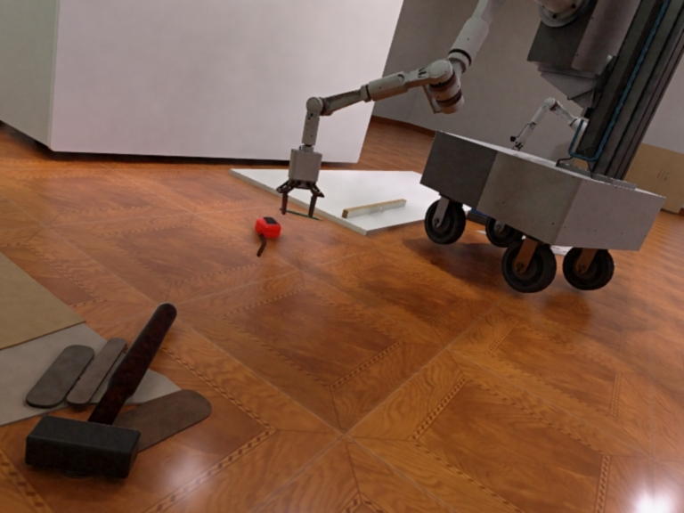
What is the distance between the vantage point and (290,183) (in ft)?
4.450

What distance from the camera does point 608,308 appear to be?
1.603 meters

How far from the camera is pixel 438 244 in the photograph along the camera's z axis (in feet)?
5.848

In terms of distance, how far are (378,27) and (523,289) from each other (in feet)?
5.838

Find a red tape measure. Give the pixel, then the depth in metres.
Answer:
[263,226], 1.329 metres

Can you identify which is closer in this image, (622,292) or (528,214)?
(528,214)

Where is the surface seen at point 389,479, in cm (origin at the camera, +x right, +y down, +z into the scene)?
(6.2, 28.8, 61.4)

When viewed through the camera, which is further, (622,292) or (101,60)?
(622,292)

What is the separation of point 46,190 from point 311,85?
1407 millimetres

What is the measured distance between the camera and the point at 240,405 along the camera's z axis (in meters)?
0.668

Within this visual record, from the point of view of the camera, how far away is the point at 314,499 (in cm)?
55.4

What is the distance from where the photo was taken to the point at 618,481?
2.427 feet

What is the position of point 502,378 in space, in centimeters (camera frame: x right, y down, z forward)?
(32.0, 24.4, 94.6)

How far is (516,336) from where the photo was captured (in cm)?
116.6

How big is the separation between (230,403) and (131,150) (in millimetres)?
1287

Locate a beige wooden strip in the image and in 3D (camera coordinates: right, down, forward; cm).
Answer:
(360, 212), at (6.8, -16.4, 176.3)

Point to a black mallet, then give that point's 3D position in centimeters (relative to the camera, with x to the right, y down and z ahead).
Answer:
(118, 452), at (-23.2, 20.3, 49.1)

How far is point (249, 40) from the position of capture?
6.204ft

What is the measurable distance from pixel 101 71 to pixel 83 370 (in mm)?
1173

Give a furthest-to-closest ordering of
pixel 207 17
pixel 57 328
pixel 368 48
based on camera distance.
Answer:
pixel 368 48
pixel 207 17
pixel 57 328

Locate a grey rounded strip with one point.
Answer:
[83,395]
